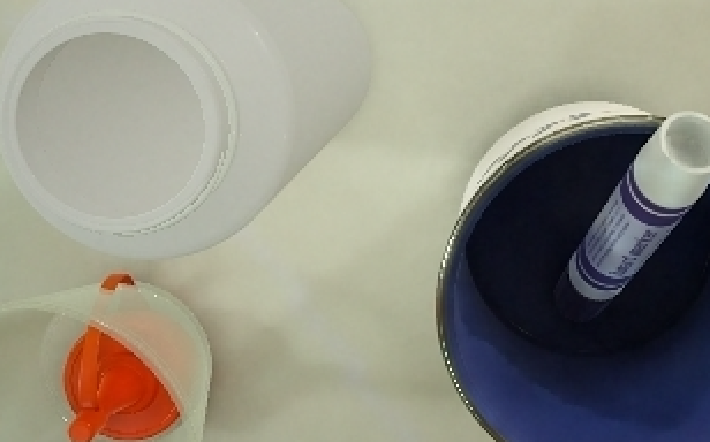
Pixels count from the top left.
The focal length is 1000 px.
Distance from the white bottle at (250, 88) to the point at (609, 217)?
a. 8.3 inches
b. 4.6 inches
b
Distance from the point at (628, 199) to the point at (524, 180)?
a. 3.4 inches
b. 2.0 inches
a
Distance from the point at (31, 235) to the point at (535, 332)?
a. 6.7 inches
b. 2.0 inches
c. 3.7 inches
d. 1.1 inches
a
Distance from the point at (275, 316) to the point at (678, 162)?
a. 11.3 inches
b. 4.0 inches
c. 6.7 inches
c
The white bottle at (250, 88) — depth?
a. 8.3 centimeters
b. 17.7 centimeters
b
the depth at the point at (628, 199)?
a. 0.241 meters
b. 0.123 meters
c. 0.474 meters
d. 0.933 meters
a
